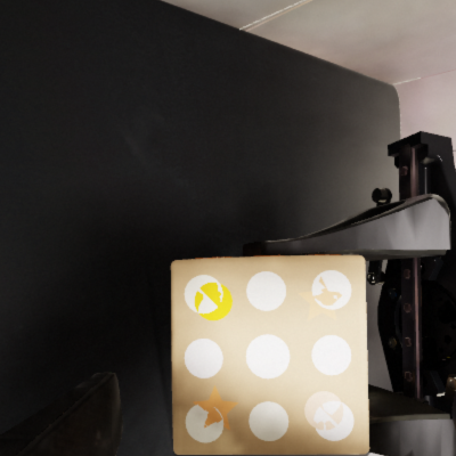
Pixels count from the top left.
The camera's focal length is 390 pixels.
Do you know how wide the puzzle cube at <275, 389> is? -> about 5.5 centimeters
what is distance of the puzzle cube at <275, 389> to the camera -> about 11.0 centimeters
